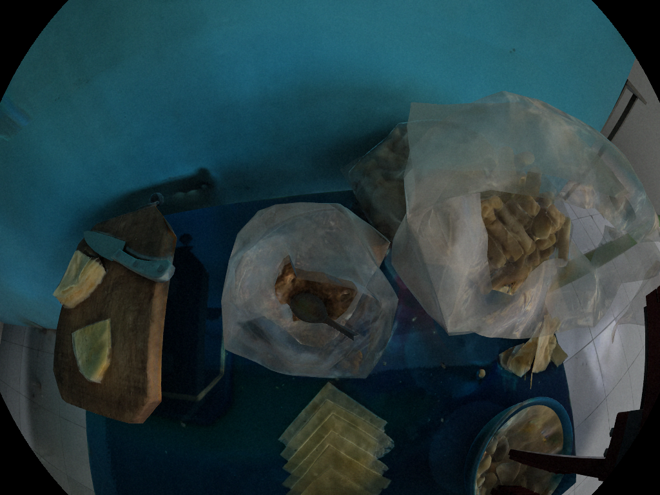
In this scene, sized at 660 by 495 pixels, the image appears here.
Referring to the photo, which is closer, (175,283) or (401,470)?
(401,470)

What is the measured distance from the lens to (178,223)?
0.30 m

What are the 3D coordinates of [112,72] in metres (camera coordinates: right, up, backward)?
(-0.250, 0.201, -0.154)

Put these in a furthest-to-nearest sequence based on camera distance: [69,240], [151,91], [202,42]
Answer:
1. [69,240]
2. [151,91]
3. [202,42]

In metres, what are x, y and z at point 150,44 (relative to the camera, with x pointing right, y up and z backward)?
(-0.190, 0.215, -0.149)

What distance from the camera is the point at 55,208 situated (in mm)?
264

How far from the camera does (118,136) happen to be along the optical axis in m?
0.23

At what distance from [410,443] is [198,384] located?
207mm

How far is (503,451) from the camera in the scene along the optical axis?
4.84 inches

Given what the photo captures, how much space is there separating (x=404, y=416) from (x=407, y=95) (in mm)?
360

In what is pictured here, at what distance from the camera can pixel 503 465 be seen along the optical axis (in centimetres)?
7.4

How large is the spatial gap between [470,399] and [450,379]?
0.105ft

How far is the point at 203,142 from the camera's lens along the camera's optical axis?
0.913 ft

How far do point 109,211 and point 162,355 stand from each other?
307 millimetres

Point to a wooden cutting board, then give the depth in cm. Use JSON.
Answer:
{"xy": [138, 379], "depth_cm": 14.5}

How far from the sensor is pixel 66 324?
16.4 cm

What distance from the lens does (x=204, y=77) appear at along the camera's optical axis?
206mm

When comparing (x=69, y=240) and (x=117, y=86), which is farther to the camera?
(x=69, y=240)
